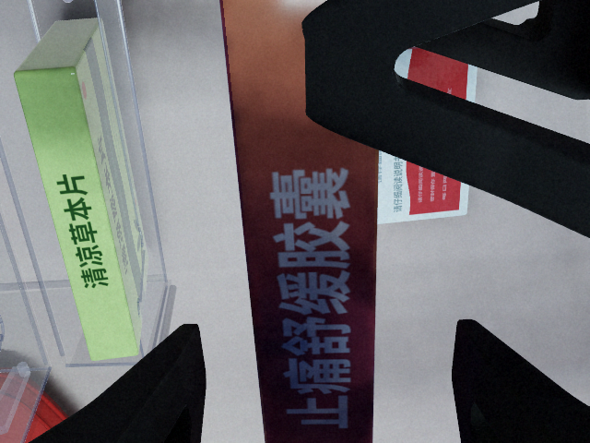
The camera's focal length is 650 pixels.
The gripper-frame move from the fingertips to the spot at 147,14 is 77 millimeters left, 13 millimeters up and 201 millimeters forward.
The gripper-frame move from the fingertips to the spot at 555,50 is 55 millimeters right, 36 millimeters up and 68 millimeters forward.
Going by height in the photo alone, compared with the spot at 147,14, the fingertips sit lower.
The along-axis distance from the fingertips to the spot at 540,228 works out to 221 millimeters.
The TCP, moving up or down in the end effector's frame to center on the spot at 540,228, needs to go 107 millimeters down.
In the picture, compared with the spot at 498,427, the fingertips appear higher.
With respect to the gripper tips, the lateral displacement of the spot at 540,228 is 125 millimeters right.
